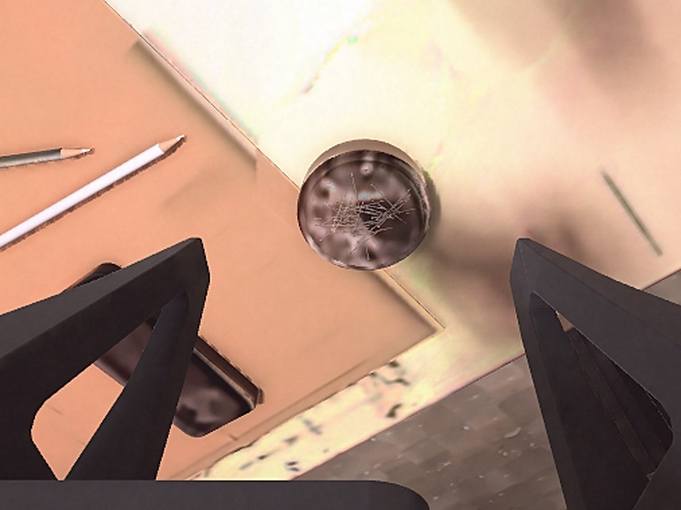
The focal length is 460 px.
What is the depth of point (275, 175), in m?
0.30
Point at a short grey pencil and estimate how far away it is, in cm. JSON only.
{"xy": [19, 158], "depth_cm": 28.5}
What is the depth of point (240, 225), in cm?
31.4
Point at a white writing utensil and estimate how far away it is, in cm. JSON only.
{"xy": [147, 154], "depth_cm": 28.3}
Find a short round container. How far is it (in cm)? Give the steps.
Pixel: (354, 185)
Edges: (297, 204), (431, 204)
Size in pixels = 431 - 297 = 134 px
Actual size ≈ 8.2 cm
Depth = focal length * actual size / size in pixels = 460 * 8.2 / 134 = 28.1 cm
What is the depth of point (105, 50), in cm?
26.3
